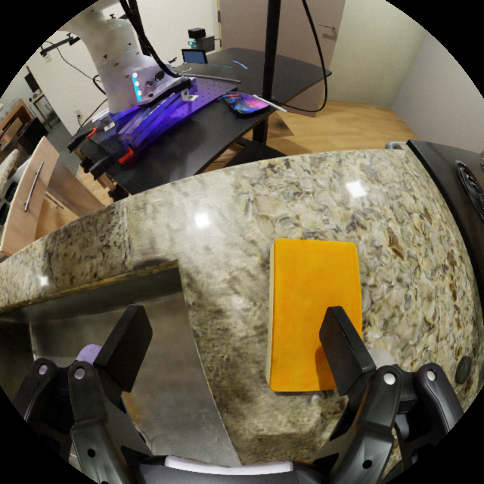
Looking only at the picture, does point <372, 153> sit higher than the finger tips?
Yes.
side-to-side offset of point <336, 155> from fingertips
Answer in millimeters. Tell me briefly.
For point <336, 155>: 123 mm to the right.
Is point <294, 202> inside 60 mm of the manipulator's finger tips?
No
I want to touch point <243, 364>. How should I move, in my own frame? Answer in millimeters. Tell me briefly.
You'd move 5 mm to the right, 69 mm down and 8 mm forward.
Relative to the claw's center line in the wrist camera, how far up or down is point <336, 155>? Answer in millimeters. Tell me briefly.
Move 89 mm up.
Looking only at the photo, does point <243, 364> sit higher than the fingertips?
No.
